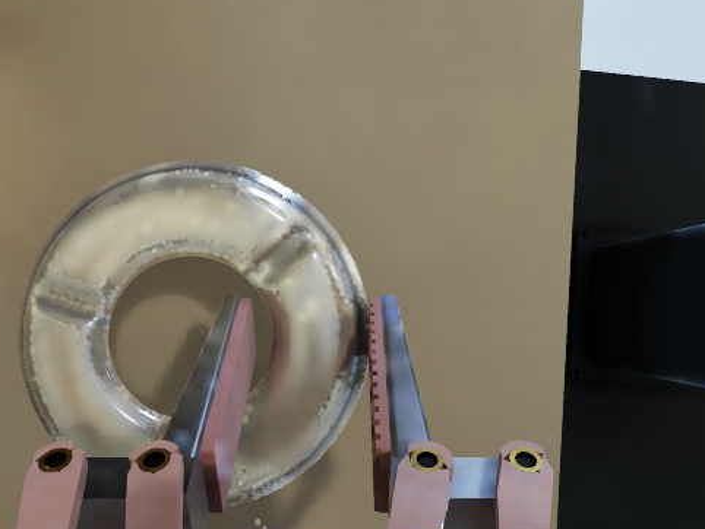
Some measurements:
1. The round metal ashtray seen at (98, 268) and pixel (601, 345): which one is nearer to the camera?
round metal ashtray seen at (98, 268)
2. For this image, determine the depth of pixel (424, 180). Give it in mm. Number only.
296
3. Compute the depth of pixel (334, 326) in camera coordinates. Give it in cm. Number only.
17.9
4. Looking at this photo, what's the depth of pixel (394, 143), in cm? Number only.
29.6
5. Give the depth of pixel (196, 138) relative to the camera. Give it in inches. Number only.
11.4
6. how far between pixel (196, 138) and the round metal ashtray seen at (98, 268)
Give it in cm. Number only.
12.6
